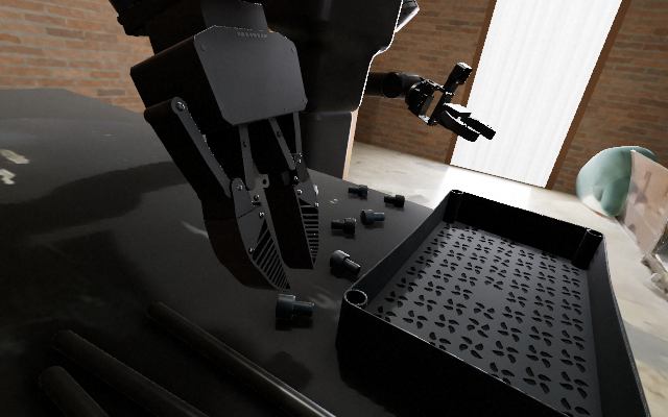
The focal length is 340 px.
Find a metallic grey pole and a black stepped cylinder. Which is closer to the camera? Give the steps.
Metallic grey pole: pixel (180, 324), depth ~ 25.6 cm
Black stepped cylinder: pixel (335, 262), depth ~ 35.4 cm
Comparison: 25.6 < 35.4
Closer to the camera: metallic grey pole
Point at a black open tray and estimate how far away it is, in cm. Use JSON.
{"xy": [440, 374], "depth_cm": 21.9}
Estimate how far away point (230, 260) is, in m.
0.197
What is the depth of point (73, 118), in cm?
77.5
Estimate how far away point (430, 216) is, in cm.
40.6
